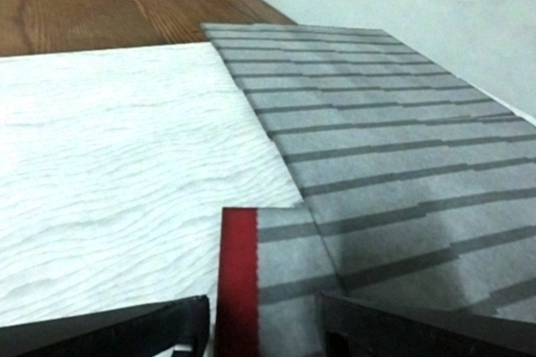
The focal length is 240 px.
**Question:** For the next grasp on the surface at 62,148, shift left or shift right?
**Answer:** Left.

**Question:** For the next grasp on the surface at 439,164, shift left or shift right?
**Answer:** Right.

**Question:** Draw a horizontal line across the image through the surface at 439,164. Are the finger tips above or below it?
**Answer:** Below.

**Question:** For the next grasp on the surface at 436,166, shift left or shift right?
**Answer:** Right.

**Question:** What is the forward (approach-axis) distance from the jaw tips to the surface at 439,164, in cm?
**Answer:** 8.8 cm.

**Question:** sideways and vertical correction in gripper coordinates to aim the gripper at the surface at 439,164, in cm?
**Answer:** Right 13.0 cm and up 5.9 cm.

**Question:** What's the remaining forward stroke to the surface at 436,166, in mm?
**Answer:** 86 mm.

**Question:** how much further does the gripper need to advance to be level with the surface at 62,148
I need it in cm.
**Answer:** 4.7 cm.

